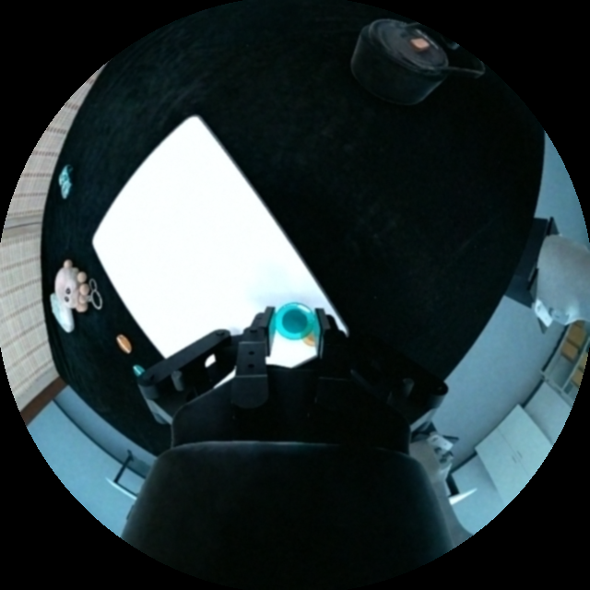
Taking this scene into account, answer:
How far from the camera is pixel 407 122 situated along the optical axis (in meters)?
0.142

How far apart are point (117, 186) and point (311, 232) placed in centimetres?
25.7

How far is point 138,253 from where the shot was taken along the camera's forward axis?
7.64 inches

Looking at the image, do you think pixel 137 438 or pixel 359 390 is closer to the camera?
pixel 359 390

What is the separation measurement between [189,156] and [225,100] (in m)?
0.076

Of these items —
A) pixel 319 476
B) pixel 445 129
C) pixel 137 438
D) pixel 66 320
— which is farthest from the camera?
pixel 137 438

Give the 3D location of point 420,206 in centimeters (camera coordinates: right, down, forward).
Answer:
(13.0, -9.1, 17.3)

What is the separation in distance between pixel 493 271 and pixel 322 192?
25.4 centimetres

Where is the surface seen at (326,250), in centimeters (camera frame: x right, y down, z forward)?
(3.0, -4.3, 19.2)

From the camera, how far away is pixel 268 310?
0.477ft

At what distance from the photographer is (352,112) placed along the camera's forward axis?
14.5cm

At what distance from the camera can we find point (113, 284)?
0.680 feet

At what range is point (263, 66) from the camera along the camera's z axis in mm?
125

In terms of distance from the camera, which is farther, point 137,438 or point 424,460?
point 137,438

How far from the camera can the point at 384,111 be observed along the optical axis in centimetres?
14.0

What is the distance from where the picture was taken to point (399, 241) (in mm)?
186

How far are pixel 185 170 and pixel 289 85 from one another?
0.468 feet

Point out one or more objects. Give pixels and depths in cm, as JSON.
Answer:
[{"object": "plush keychain", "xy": [76, 292], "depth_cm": 19.5}, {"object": "lidded pot", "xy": [380, 84], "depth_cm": 11.0}]
